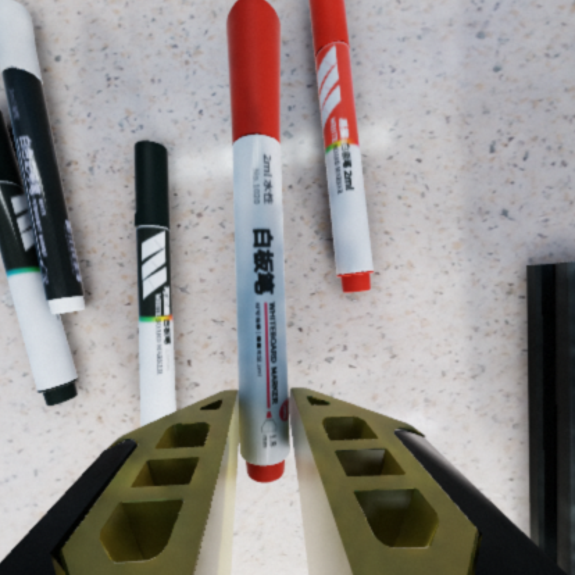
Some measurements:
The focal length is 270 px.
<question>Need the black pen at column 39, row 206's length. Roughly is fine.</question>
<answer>Maybe 4 inches.</answer>
